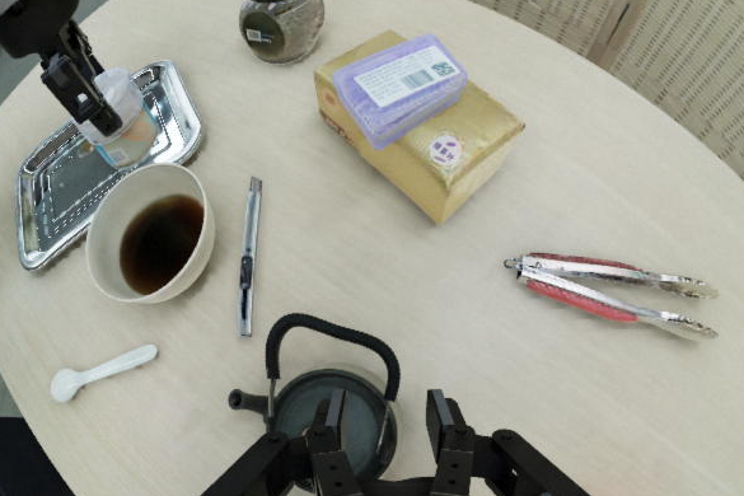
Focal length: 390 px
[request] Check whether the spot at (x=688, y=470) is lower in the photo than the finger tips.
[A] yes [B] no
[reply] A
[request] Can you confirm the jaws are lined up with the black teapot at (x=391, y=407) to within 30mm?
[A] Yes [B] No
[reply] A
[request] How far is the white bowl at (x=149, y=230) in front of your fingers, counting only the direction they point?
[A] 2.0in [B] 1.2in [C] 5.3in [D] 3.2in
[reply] C
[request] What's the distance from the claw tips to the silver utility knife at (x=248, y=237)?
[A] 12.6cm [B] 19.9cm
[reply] B
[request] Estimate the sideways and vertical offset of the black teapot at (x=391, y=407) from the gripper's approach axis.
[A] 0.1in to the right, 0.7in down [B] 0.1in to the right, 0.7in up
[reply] A
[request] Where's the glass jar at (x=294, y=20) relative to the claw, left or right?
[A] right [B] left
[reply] B
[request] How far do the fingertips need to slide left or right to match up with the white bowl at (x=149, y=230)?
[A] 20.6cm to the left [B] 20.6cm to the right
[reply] A
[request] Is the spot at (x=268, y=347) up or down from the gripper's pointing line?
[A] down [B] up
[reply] B
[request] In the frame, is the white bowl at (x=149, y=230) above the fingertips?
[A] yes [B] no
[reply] A
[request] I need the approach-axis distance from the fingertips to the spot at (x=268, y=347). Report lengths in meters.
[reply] 0.021m
